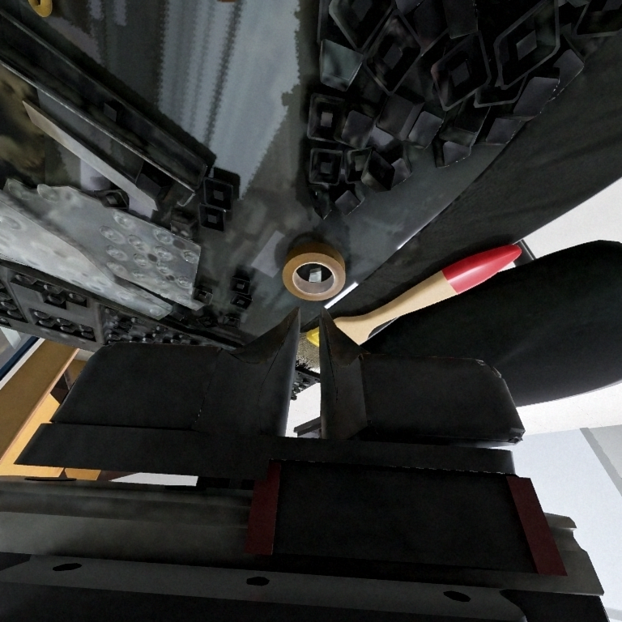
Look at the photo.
Query: From this vantage point, how far off is the white rubber dome sheet @ (17, 224) (inches)? Just the number.
Result: 6.8
Query: Tell me how far into the scene the long black keycap @ (74, 80) sits, measured from the camera. In inches, please. Just the number.
Result: 4.6
Query: Tell me how far it is between the long black keycap @ (74, 80) and the white rubber dome sheet @ (17, 224). In inches, please. Just the number.
Result: 4.8
